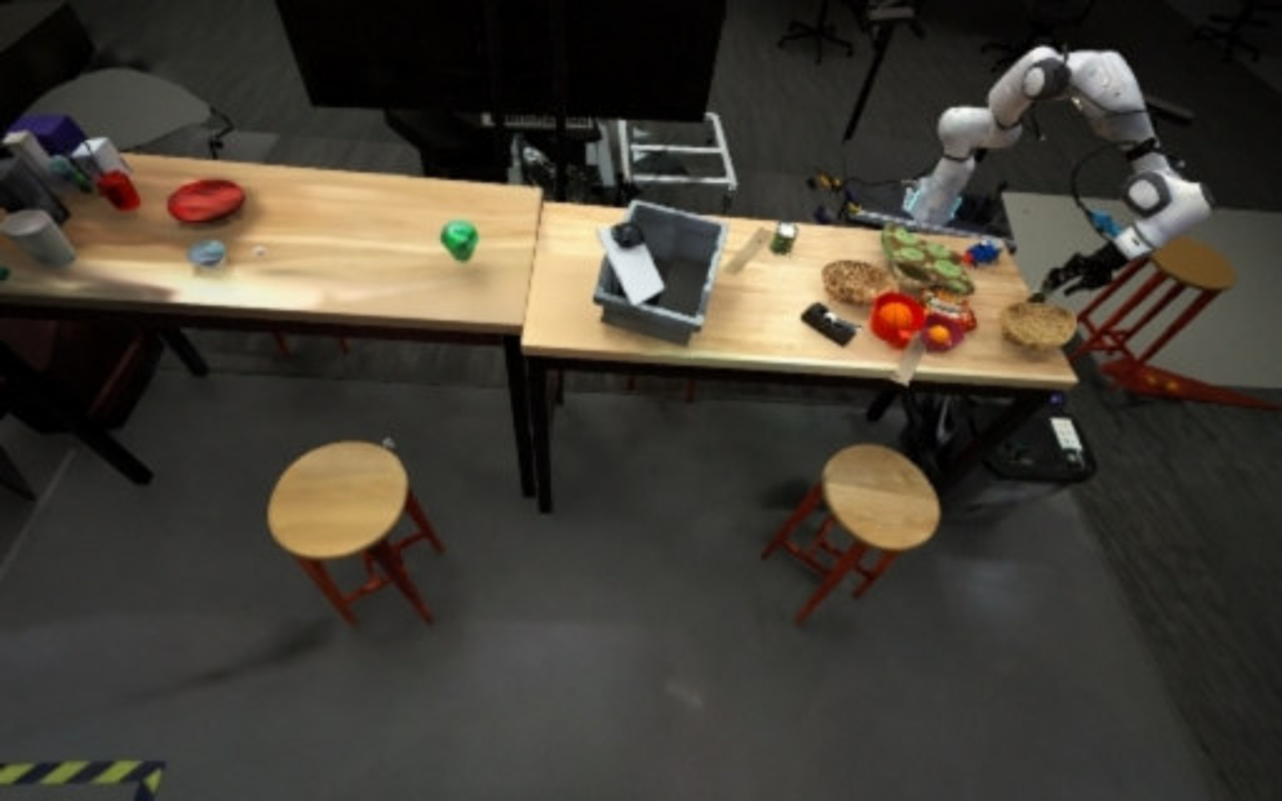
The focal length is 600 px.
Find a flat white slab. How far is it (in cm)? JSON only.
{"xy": [647, 281], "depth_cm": 157.2}
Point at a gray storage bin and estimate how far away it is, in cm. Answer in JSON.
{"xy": [704, 241], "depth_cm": 166.9}
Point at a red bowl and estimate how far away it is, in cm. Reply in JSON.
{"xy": [887, 329], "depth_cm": 160.4}
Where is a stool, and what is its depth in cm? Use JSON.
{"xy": [872, 494], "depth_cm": 175.0}
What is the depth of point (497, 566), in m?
2.21
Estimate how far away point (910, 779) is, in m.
1.92
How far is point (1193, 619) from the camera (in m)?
2.33
